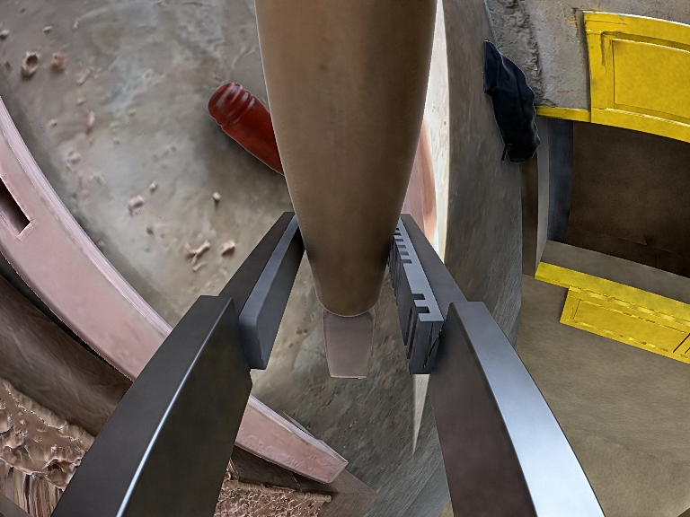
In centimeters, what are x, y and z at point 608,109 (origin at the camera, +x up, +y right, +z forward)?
(33.7, 59.3, 46.6)

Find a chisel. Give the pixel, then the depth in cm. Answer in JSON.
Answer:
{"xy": [344, 155], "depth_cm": 5.1}

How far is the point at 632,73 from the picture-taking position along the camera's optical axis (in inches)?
14.24

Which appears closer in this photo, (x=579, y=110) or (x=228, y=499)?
(x=228, y=499)

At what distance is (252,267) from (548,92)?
812 mm

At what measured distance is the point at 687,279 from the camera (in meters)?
0.705

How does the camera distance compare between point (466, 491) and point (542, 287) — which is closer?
point (466, 491)

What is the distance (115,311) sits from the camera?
11.7 centimetres

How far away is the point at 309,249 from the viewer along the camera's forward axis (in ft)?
0.269

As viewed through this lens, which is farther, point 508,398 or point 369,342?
point 369,342

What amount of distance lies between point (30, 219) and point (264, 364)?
12.6cm

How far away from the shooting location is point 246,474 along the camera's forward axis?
0.611 ft

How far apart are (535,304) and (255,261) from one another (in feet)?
4.890

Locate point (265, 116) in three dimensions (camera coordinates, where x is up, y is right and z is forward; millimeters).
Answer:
(96, -54, 191)

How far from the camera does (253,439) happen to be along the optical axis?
0.619 ft

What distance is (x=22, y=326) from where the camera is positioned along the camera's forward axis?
0.321ft

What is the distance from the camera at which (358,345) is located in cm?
14.6

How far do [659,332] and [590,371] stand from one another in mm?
673

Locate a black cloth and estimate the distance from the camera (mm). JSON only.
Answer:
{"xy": [518, 118], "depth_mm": 554}
